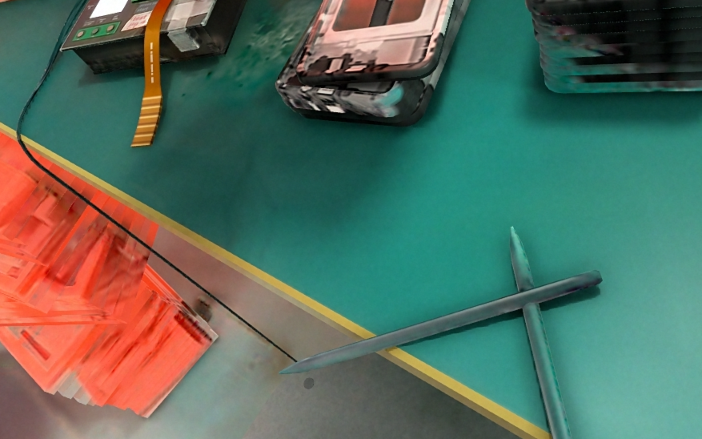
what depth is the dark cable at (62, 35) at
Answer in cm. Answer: 47.6 cm
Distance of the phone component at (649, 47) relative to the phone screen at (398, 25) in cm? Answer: 11.7 cm
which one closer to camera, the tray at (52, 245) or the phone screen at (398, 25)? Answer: the phone screen
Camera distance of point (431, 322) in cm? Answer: 24.3 cm
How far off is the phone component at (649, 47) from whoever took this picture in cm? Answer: 24.3 cm
